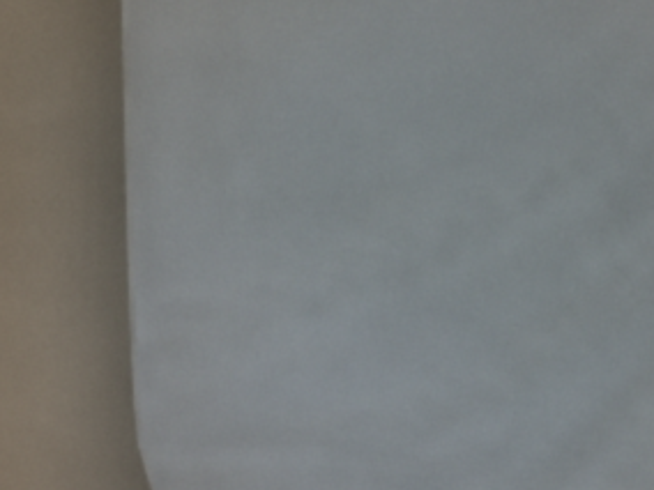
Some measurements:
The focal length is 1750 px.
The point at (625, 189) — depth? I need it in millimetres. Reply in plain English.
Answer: The camera sees the point at (625, 189) at a depth of 180mm.
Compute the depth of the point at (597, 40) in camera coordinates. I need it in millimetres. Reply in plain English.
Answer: The picture puts the point at (597, 40) at a depth of 176mm.
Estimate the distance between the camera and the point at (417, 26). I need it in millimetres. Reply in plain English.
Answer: The point at (417, 26) sits 168mm from the camera.
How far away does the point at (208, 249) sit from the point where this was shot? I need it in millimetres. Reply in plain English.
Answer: From where the picture was taken, the point at (208, 249) is about 169mm away.
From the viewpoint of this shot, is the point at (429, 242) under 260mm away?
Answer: yes
